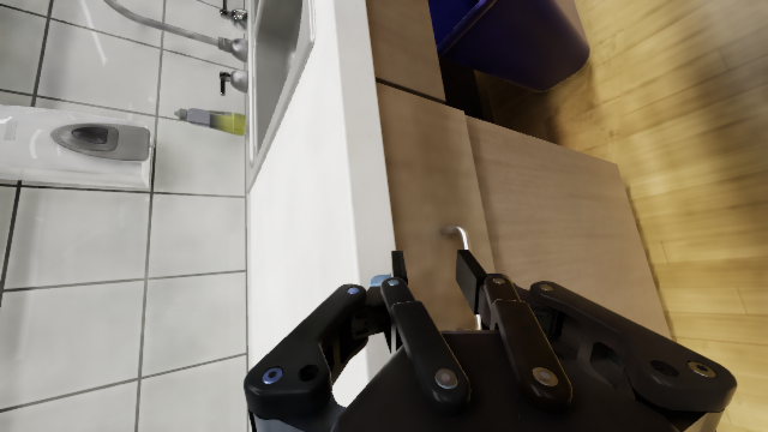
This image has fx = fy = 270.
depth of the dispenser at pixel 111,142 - 546 millimeters
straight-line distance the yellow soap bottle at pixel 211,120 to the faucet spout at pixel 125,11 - 284 millimeters
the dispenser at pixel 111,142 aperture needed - 71 millimeters
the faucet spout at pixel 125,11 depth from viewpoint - 633 millimeters
